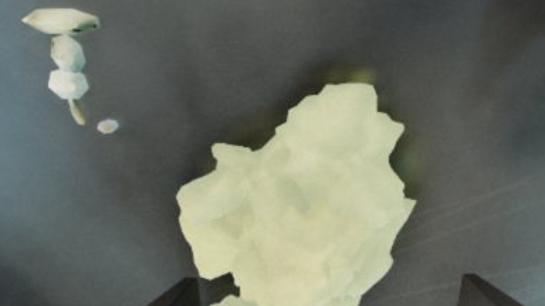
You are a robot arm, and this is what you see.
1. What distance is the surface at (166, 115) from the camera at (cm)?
The surface at (166, 115) sits 13 cm from the camera.
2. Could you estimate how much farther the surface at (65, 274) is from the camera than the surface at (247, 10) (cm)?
In this image, the surface at (65, 274) is behind the surface at (247, 10) by roughly 3 cm.
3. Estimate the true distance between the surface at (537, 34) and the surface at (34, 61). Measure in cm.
The surface at (537, 34) and the surface at (34, 61) are 12 cm apart.
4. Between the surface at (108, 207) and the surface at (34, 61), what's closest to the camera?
Between the surface at (108, 207) and the surface at (34, 61), the lens is nearest to the surface at (34, 61).
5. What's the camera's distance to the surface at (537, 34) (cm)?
The distance between the lens and the surface at (537, 34) is 10 cm.
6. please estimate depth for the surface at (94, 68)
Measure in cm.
Measured from the camera, the surface at (94, 68) is 12 cm away.
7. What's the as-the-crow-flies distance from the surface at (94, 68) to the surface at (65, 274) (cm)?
Going straight from the surface at (94, 68) to the surface at (65, 274) covers 7 cm.
